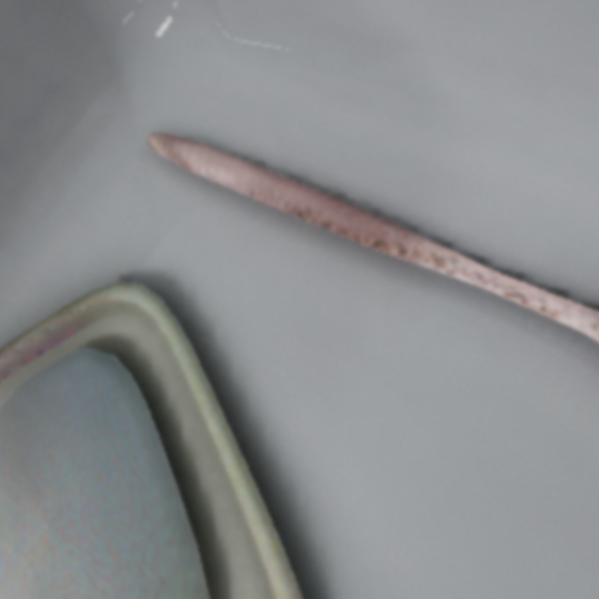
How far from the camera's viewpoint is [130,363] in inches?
5.90

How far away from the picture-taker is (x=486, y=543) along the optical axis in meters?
0.136

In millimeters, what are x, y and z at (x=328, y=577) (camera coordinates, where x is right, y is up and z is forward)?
(1, -65, 137)

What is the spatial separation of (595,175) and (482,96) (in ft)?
0.115

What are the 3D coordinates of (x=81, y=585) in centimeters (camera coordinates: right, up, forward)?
(-5.6, -6.7, 11.4)

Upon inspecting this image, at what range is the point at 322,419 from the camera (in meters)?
0.146

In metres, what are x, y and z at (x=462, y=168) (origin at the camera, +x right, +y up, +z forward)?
(0.046, 0.045, 0.152)

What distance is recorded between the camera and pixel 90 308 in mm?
150

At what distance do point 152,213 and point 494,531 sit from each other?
0.449 ft

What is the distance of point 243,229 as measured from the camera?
0.163 meters

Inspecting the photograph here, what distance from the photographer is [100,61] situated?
16.7cm

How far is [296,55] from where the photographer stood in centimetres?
16.1

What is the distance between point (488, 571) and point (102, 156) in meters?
0.180

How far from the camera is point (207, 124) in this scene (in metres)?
0.174

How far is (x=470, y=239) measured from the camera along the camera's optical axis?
0.150m
